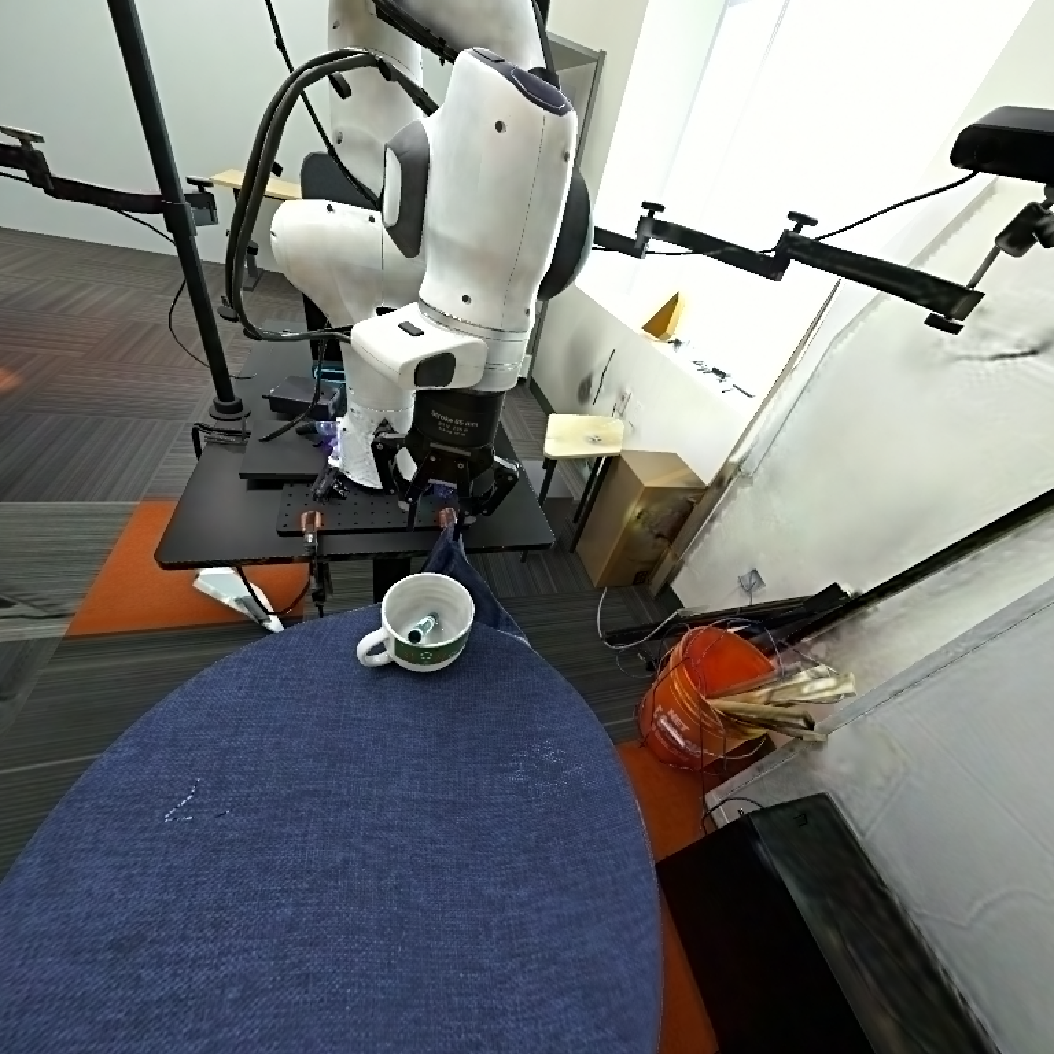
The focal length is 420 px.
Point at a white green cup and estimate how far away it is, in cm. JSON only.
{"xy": [434, 656], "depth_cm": 52.2}
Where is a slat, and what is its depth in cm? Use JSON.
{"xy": [751, 714], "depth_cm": 96.9}
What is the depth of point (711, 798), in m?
1.198
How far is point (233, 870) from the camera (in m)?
0.388
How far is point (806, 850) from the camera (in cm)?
77.3
